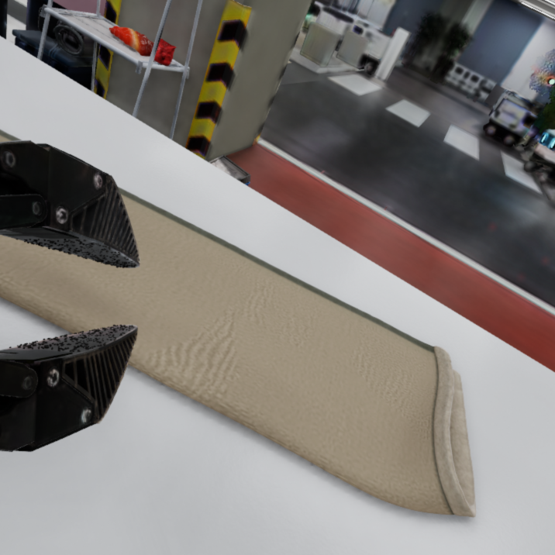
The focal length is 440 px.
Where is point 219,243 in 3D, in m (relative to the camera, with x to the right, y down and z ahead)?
(-0.053, -0.031, 0.397)

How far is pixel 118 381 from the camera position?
0.172 meters

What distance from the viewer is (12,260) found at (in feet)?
0.944

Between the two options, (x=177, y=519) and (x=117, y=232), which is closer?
(x=117, y=232)

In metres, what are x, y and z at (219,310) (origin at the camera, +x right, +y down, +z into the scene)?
(-0.044, 0.025, 0.330)

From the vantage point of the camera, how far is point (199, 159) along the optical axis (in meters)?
0.525

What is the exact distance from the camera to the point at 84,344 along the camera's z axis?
6.24 inches

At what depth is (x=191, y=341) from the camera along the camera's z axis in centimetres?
29.5

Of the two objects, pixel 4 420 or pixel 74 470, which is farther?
pixel 74 470

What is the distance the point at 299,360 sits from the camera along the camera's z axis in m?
0.323

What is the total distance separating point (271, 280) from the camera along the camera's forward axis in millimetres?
385

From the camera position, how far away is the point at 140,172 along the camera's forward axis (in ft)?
1.467

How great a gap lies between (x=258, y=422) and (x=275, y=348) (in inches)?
2.67

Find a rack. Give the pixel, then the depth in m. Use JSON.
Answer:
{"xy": [139, 63], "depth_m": 1.811}

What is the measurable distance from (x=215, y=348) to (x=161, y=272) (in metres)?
0.080

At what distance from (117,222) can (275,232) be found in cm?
30.0

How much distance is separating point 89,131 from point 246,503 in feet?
1.350

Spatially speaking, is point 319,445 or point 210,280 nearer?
point 319,445
